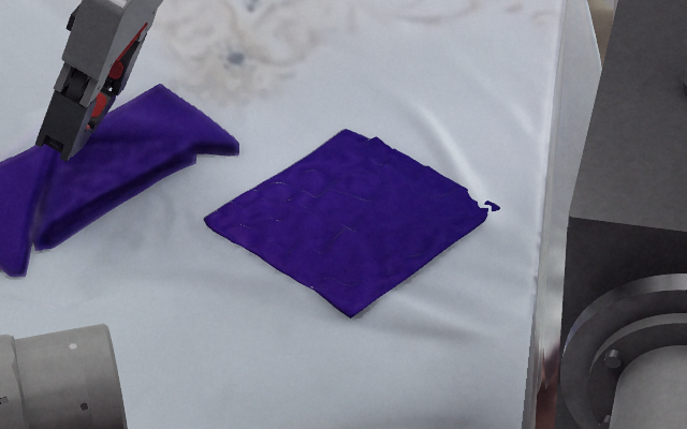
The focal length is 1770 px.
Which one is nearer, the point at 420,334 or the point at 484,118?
the point at 420,334

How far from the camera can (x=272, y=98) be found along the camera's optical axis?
2.180m

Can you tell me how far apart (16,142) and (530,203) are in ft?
2.041

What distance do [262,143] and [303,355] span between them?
0.371m

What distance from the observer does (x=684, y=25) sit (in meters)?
1.255

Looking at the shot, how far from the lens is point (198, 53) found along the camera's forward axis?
226.2cm

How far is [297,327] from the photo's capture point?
1.856m

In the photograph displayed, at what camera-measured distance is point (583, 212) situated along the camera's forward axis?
109.7 cm

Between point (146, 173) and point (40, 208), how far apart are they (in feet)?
0.420

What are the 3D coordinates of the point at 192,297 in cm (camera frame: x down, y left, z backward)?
(8.9, 16.2, -189.8)

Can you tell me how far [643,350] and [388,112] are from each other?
1.094 m

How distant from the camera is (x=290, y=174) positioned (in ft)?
6.739

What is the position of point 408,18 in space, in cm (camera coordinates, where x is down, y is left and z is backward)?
(-25.6, -8.5, -230.8)

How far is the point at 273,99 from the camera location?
7.145ft

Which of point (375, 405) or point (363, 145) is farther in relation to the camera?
point (363, 145)

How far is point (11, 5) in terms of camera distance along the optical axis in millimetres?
2364

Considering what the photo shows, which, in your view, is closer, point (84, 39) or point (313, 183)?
point (84, 39)

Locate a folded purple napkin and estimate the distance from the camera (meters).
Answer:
[344, 218], 1.987 meters
